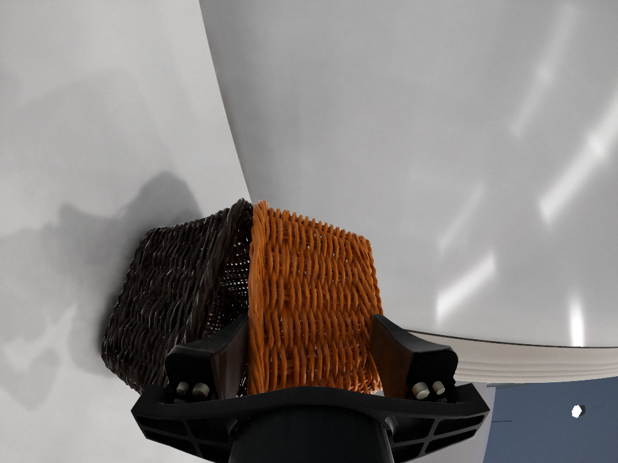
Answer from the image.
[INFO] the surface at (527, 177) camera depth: 11.3 in
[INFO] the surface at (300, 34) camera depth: 9.1 in
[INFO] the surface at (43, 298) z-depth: 4.7 in
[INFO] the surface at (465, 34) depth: 7.2 in
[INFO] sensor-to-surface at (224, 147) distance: 13.5 in
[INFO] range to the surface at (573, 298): 19.6 in
